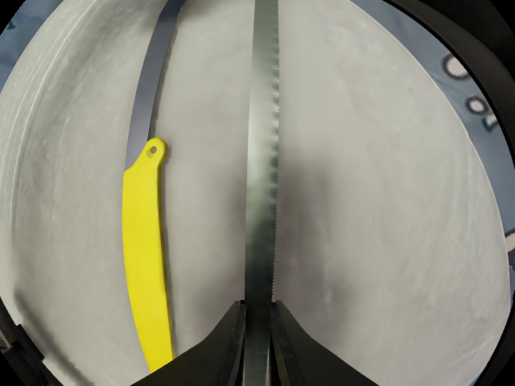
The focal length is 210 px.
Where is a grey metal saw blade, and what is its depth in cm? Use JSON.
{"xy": [266, 141], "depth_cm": 7.6}
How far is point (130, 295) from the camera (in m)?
0.106
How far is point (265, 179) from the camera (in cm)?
7.7
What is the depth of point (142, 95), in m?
0.105
